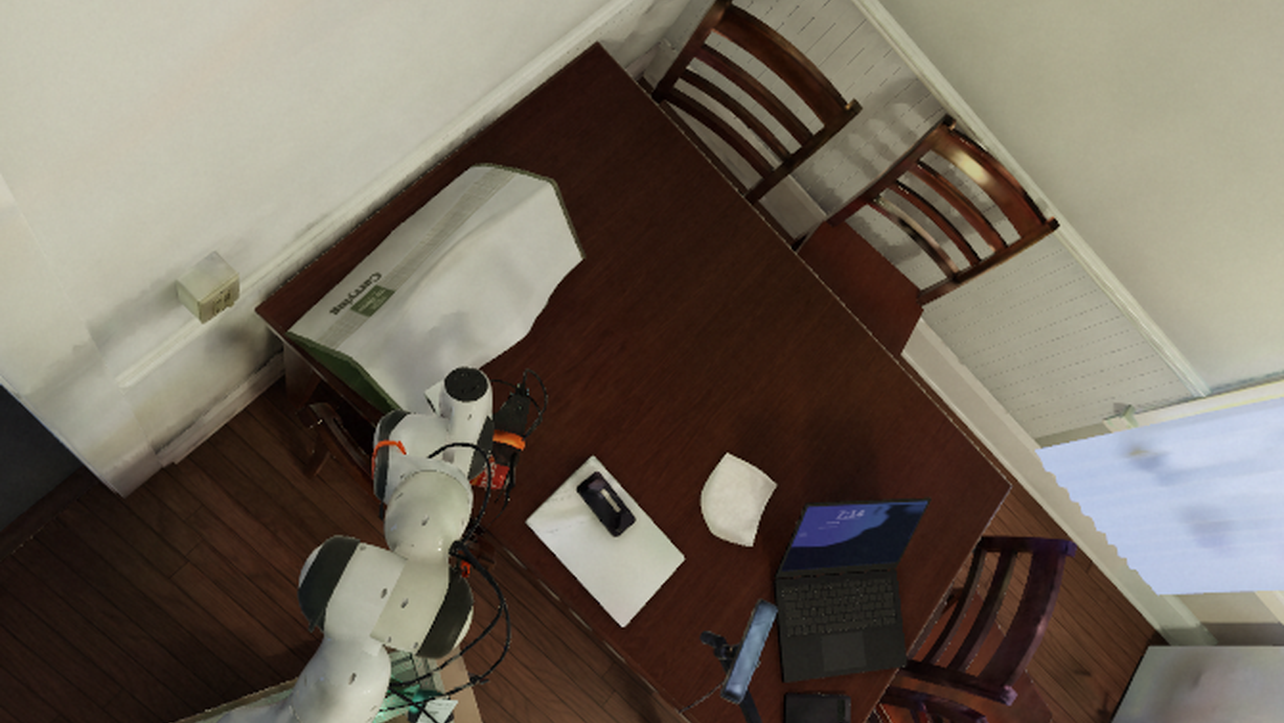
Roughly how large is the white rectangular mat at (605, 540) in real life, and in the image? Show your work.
Physical size ≈ 29.4 cm
Endpoints: (559, 489), (653, 592)
Size in pixels = √((653 - 559)² + (592 - 489)²) = 139 px
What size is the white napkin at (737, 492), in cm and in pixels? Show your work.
Physical size ≈ 17.8 cm
Endpoints: (720, 536), (749, 464)
Size in pixels = √((749 - 720)² + (536 - 464)²) = 78 px
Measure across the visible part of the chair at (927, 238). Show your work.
Physical size ≈ 40.6 cm
Endpoints: (876, 176), (964, 283)
Size in pixels = √((964 - 876)² + (283 - 176)²) = 139 px
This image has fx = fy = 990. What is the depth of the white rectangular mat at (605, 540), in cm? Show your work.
Distance = focal length · physical size / size in pixels = 990 · 29.4 / 139 = 209.4 cm
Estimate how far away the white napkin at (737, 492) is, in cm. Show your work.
Distance = focal length · physical size / size in pixels = 990 · 17.8 / 78 = 225.9 cm
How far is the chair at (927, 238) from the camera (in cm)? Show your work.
Distance = focal length · physical size / size in pixels = 990 · 40.6 / 139 = 289.2 cm
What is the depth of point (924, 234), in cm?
279.8
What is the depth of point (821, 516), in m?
2.120
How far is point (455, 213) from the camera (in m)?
1.974
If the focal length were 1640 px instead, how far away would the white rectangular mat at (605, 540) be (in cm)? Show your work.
Distance = focal length · physical size / size in pixels = 1640 · 29.4 / 139 = 346.9 cm
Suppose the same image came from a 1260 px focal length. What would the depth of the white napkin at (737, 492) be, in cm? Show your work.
Distance = focal length · physical size / size in pixels = 1260 · 17.8 / 78 = 287.5 cm
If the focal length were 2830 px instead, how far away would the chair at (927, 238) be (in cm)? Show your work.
Distance = focal length · physical size / size in pixels = 2830 · 40.6 / 139 = 826.6 cm
